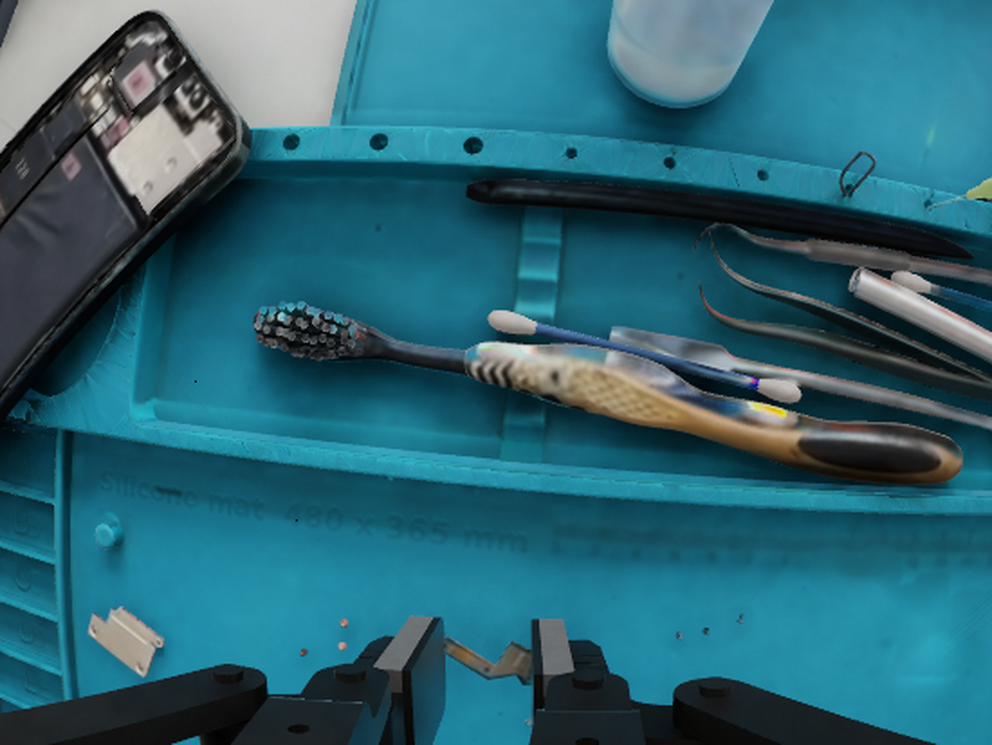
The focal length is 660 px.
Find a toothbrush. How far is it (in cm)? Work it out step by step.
Position in the image: (758, 432)
Edge pixels: (602, 414), (616, 351)
Apparent span = √((616 - 602)² + (414 - 351)²) = 65 px
Real span ≈ 1.5 cm
Distance = focal length × real span / apparent span = 660 × 1.5 / 65 = 15.2 cm
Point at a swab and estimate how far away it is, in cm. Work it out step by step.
Position in the image: (536, 329)
Edge pixels: (489, 317), (800, 395)
Apparent span = √((800 - 489)² + (395 - 317)²) = 321 px
Real span ≈ 8.0 cm
Distance = focal length × real span / apparent span = 660 × 8.0 / 321 = 16.4 cm
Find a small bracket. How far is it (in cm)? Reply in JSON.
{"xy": [518, 664], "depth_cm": 13.3}
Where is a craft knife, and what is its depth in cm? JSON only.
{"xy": [911, 309], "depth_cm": 15.6}
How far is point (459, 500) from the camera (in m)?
0.165
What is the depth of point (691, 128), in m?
0.168
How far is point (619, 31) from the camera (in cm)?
14.7
